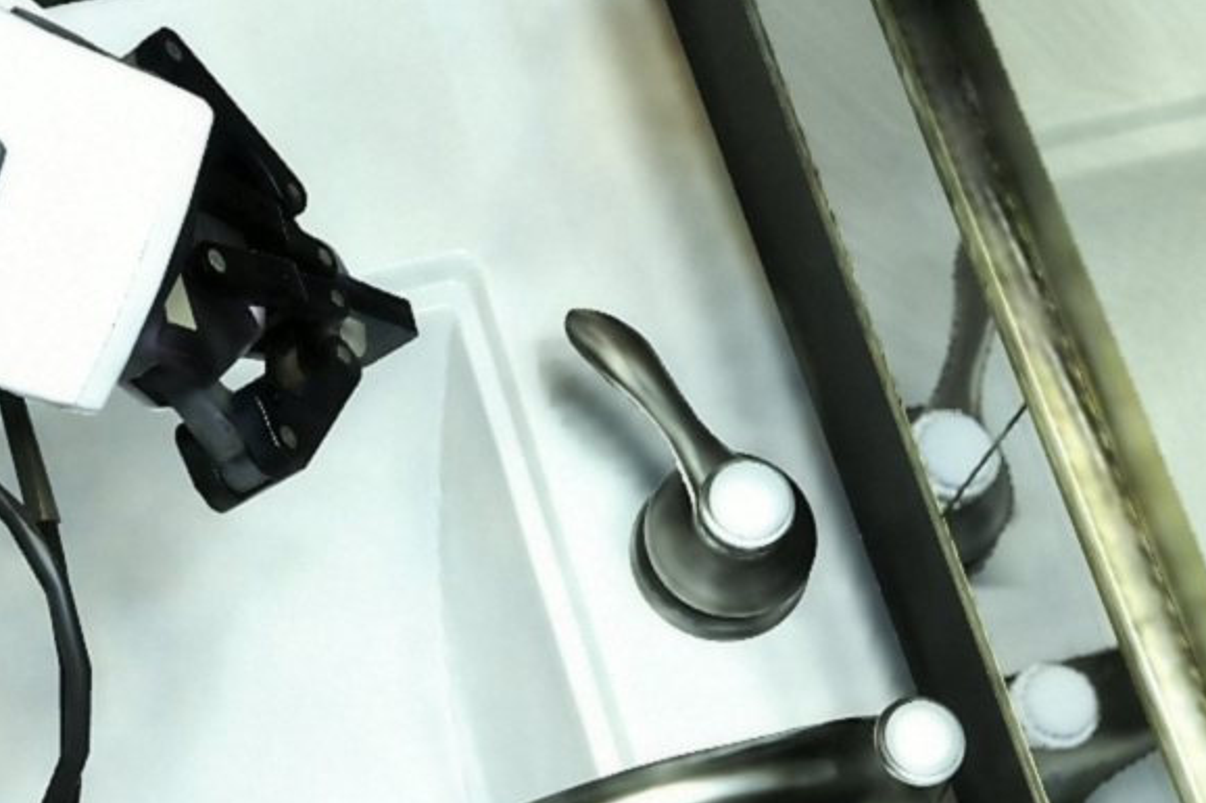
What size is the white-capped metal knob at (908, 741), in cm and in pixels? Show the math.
Actual size ≈ 2.8 cm
Opposite edges: (874, 741), (965, 741)
Size in pixels = 965 - 874 = 91 px
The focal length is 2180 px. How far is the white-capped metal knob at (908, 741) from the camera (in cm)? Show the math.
Distance = focal length · actual size / size in pixels = 2180 · 2.8 / 91 = 67.1 cm
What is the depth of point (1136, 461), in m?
0.55
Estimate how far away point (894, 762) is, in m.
0.65
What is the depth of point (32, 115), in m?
0.40
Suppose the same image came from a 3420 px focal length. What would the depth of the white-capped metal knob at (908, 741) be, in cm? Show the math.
Distance = focal length · actual size / size in pixels = 3420 · 2.8 / 91 = 105.2 cm
